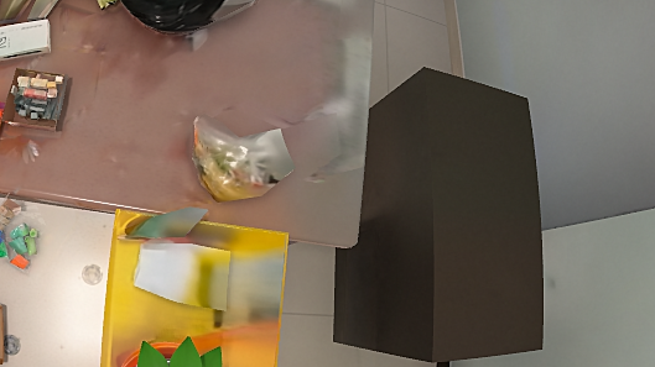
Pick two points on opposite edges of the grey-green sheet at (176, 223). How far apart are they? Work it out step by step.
Actual span ~ 13.2 cm
Edge pixels: (135, 235), (201, 217)
Span in pixels = sqrt((201 - 135)**2 + (235 - 217)**2) = 68 px
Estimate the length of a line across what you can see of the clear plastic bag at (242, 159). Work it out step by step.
Actual span ~ 23.2 cm
Edge pixels: (192, 156), (293, 163)
Span in pixels = sqrt((293 - 192)**2 + (163 - 156)**2) = 101 px
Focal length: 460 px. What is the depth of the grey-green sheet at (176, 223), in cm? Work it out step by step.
Depth = focal length * actual span / span in pixels = 460 * 13.2 / 68 = 89.3 cm
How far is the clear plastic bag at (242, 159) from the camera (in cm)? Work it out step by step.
Depth = focal length * actual span / span in pixels = 460 * 23.2 / 101 = 105.7 cm
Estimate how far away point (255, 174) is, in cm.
104.2
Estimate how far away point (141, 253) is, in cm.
84.1
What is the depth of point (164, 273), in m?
0.84
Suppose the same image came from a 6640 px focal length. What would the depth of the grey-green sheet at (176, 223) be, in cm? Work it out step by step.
Depth = focal length * actual span / span in pixels = 6640 * 13.2 / 68 = 1288.9 cm
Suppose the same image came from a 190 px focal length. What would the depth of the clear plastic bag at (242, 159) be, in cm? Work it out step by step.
Depth = focal length * actual span / span in pixels = 190 * 23.2 / 101 = 43.6 cm
